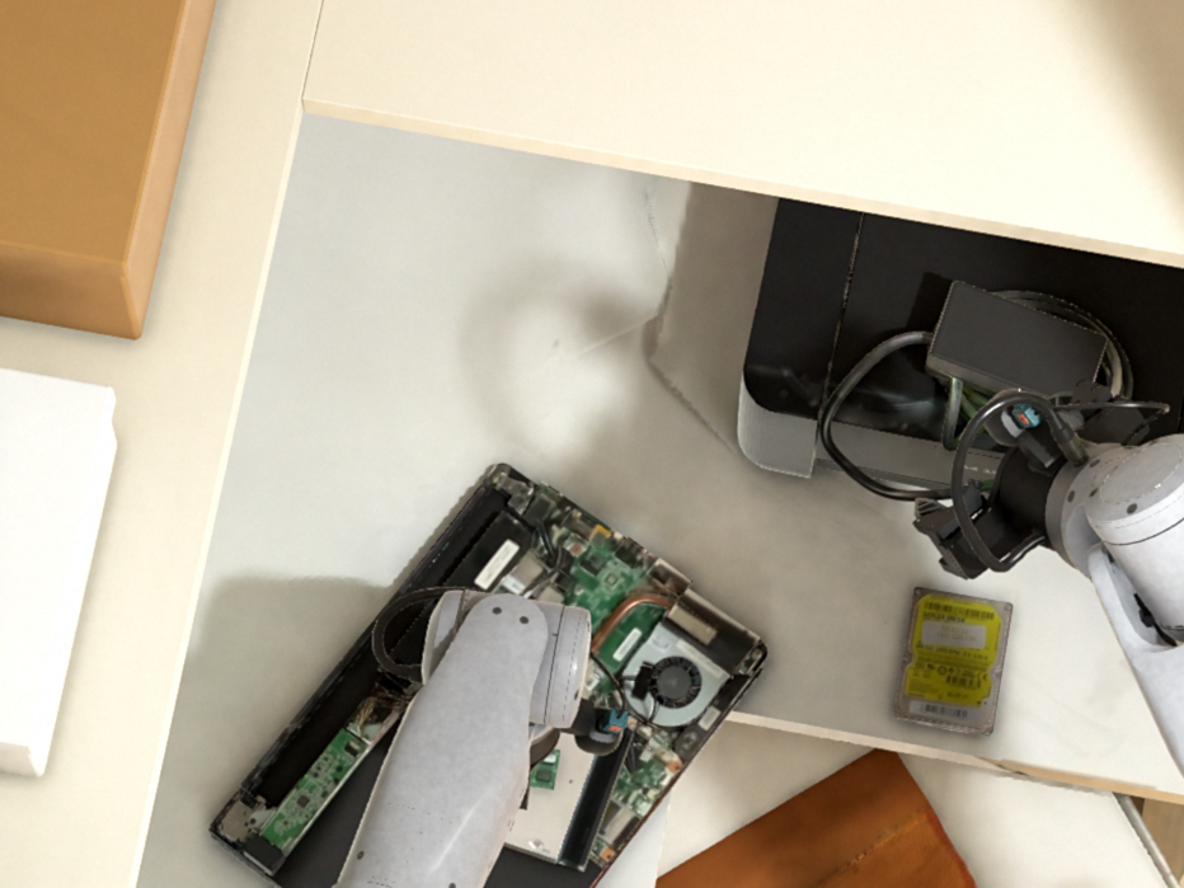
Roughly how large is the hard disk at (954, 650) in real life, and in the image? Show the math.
Real size ≈ 9.6 cm
Edges: (942, 727), (964, 594)
Size in the image = √((964 − 942)² + (727 − 594)²) = 135 px
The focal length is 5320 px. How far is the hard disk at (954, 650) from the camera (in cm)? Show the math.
Distance from the camera = focal length × real size ÷ size in the image = 5320 × 9.6 ÷ 135 = 378.3 cm
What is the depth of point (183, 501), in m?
3.02
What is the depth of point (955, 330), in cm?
352.0
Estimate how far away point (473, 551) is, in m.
3.68
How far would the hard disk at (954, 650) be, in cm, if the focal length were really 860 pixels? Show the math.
Distance from the camera = focal length × real size ÷ size in the image = 860 × 9.6 ÷ 135 = 61.2 cm
